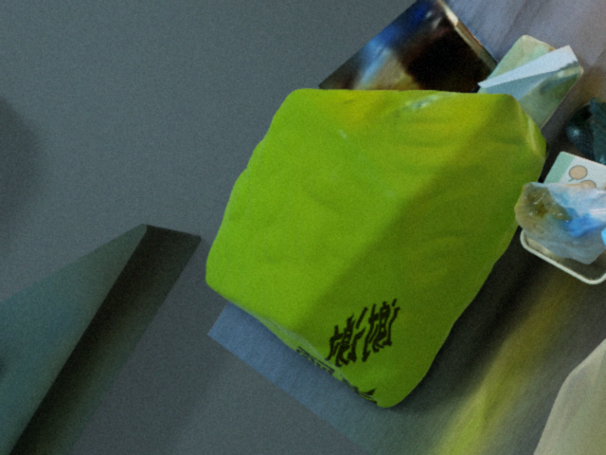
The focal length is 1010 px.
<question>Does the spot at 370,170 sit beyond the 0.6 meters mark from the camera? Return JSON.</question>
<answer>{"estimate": true}</answer>
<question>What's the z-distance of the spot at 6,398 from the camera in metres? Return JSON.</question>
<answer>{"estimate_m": 1.97}</answer>
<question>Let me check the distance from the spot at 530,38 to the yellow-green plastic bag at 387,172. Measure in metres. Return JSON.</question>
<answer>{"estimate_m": 0.30}</answer>
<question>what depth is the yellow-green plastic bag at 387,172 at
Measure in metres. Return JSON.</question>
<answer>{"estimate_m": 1.10}</answer>
